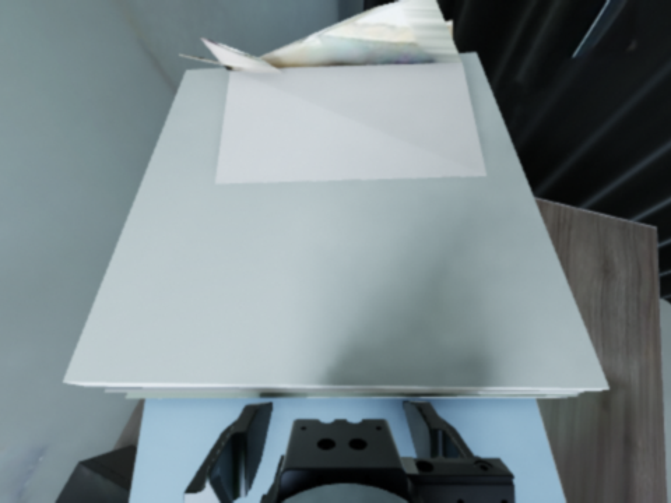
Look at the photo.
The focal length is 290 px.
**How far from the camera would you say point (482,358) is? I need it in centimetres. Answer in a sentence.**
The camera sees point (482,358) at a depth of 13.2 centimetres.

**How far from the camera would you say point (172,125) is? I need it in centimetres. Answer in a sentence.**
The camera sees point (172,125) at a depth of 21.9 centimetres.

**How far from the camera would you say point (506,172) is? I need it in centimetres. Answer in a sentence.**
The camera sees point (506,172) at a depth of 18.0 centimetres.

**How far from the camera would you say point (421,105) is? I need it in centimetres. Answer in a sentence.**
The camera sees point (421,105) at a depth of 20.1 centimetres.

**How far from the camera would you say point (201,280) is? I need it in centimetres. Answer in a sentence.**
The camera sees point (201,280) at a depth of 15.8 centimetres.

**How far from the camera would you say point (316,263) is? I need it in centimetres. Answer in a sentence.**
The camera sees point (316,263) at a depth of 15.9 centimetres.

